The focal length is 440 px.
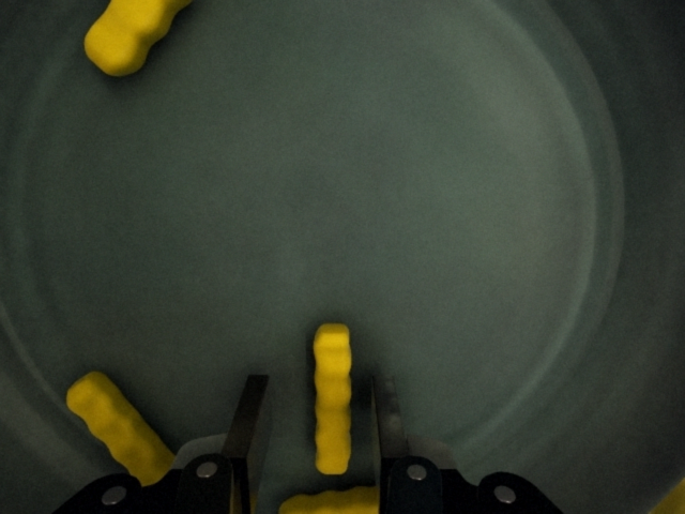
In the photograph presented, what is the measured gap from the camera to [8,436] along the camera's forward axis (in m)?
0.145

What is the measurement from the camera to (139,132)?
0.419ft

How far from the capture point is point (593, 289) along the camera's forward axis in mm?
141

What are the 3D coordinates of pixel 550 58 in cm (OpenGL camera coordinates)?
(5.7, 5.4, -12.2)

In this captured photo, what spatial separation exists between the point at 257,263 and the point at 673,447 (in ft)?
0.449

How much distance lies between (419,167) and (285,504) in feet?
0.414

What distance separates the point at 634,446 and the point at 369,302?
9.4 cm

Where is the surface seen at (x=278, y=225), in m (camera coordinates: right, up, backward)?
(-0.020, 0.010, -0.136)

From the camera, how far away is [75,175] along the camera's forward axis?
0.131 m

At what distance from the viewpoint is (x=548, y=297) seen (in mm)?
142

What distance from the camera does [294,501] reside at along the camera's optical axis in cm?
15.8

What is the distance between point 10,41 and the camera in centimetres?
11.8

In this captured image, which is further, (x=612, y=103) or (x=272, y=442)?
(x=272, y=442)

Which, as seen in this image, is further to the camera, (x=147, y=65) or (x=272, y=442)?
(x=272, y=442)

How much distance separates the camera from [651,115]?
4.76 inches

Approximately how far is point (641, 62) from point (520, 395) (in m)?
0.107

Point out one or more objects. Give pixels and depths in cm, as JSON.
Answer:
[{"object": "yellow potato chip", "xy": [331, 337], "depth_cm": 13.5}]
